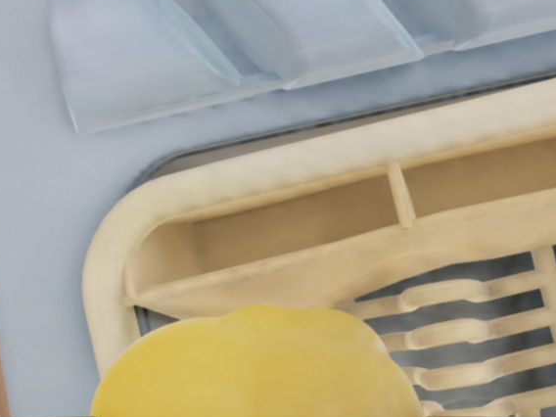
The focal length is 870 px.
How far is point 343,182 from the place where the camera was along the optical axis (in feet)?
0.63

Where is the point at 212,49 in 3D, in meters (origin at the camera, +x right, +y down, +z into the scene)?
(-0.012, -0.030, 0.163)

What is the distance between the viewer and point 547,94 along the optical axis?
151 millimetres

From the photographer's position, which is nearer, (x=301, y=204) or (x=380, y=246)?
(x=380, y=246)

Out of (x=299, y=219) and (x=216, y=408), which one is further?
(x=299, y=219)

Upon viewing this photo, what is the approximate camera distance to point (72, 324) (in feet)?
0.58

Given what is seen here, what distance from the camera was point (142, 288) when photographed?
0.17 m

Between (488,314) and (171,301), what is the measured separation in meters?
0.09

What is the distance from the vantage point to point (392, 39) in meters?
0.15

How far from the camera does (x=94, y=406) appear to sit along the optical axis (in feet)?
0.38

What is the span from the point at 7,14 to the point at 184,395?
0.10 metres

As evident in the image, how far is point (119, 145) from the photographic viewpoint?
173mm

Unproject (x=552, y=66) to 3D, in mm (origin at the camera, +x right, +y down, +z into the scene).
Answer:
(51, -26, 160)

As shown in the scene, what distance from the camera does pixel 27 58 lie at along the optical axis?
175 mm

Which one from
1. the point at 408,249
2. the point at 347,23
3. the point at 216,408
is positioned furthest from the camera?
the point at 408,249

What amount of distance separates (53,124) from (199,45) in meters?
0.04

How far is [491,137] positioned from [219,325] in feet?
0.22

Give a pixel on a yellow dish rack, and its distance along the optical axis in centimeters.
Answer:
[433,167], 19.8 centimeters
